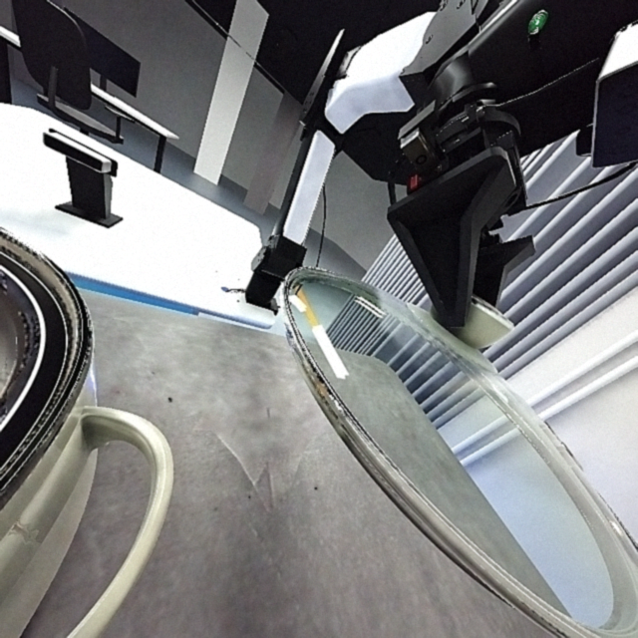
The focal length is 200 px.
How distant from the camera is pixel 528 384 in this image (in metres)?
0.802

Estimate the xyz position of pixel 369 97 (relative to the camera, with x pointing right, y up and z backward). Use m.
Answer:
(0.066, 0.289, -0.265)

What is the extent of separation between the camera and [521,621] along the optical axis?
0.221 metres

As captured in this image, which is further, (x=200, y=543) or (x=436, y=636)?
(x=436, y=636)

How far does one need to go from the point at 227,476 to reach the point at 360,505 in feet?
0.493

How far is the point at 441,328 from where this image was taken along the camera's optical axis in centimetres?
12.6

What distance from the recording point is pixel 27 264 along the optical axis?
103mm

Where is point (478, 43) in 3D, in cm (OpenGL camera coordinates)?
(10.5, 18.1, -13.4)

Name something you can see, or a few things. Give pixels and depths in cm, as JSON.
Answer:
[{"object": "clear lid", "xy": [464, 422], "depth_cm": 7.3}]

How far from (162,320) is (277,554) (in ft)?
0.937

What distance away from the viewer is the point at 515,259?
0.150 m

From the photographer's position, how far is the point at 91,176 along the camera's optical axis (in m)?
0.323

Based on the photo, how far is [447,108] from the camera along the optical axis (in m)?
0.147

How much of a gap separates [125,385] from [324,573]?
0.800 ft

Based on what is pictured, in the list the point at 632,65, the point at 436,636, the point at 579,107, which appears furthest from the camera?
the point at 436,636

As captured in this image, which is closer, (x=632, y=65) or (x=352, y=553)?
(x=632, y=65)

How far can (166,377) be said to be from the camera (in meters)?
0.224

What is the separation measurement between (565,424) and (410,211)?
3.537ft
